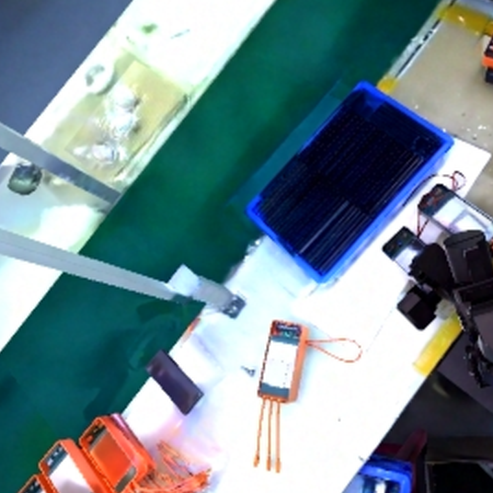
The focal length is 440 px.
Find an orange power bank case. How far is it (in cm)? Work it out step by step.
Location: (302, 333)
Edge pixels: (275, 402), (290, 322)
Size in the image = √((290 − 275)² + (402 − 322)²) = 81 px
Real size ≈ 15.1 cm
Distance = focal length × real size ÷ size in the image = 440 × 15.1 ÷ 81 = 82.0 cm
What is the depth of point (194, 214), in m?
1.04
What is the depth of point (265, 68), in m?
1.09
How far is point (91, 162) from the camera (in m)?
1.18
